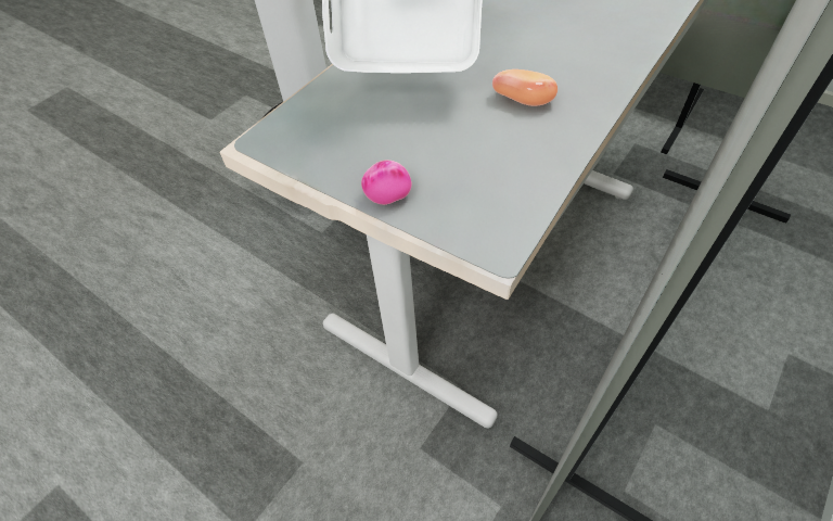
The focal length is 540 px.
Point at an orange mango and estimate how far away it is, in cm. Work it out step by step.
Pixel: (522, 88)
Opposite edges: (492, 80), (556, 93)
Span in pixels = sqrt((556 - 492)^2 + (93 - 80)^2) = 65 px
Physical span: about 12.5 cm
Distance = focal length * physical span / span in pixels = 540 * 12.5 / 65 = 103.8 cm
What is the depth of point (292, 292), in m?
1.776
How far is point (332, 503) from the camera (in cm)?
137.5
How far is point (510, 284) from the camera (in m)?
0.816
